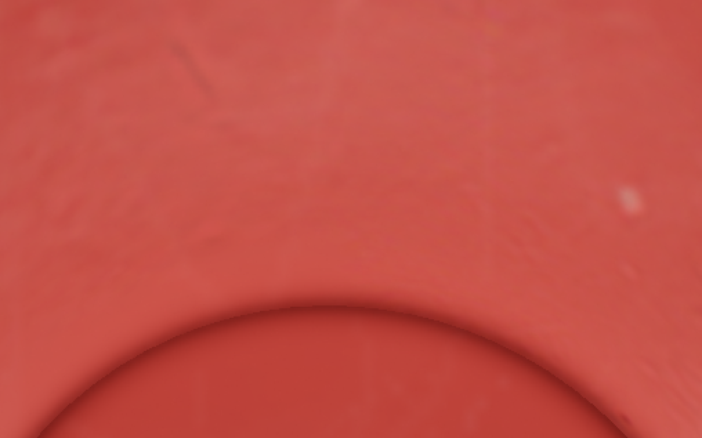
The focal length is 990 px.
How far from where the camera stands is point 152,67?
0.082m

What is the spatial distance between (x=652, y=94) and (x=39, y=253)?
5.3 cm

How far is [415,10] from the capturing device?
83 mm

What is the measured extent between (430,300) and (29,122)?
5.1cm

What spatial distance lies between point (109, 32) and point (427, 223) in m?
0.039

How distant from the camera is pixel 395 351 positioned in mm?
110

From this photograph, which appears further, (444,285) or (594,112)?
(444,285)

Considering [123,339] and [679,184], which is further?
[123,339]

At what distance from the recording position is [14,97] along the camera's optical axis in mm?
76

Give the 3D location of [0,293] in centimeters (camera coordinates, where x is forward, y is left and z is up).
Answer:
(8.5, 3.0, -0.6)

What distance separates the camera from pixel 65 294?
0.093 metres

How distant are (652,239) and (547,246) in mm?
13

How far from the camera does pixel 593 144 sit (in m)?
0.085

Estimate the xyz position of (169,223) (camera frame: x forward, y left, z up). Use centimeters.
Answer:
(9.6, 1.8, 0.0)

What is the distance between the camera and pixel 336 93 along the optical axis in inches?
3.55

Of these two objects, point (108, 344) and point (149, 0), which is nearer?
point (149, 0)

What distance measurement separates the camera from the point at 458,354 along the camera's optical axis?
0.365ft

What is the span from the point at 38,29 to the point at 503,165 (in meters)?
0.043

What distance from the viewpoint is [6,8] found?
0.071 m

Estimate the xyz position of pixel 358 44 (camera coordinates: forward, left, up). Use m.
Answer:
(0.086, -0.001, 0.015)

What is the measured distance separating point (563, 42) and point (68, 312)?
5.2cm
